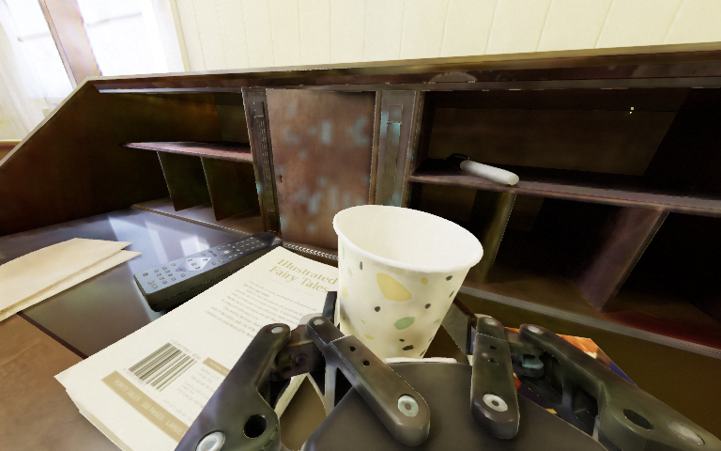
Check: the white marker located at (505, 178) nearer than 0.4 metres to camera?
yep
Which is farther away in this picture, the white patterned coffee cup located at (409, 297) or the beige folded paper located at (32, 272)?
the beige folded paper
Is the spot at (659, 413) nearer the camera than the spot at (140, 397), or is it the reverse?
the spot at (659, 413)
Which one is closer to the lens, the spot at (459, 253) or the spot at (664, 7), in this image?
the spot at (459, 253)
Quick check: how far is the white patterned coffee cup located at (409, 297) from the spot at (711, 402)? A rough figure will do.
0.28 metres
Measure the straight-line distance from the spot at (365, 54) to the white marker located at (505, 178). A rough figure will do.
0.45 metres
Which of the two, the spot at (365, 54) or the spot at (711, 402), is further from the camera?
the spot at (365, 54)
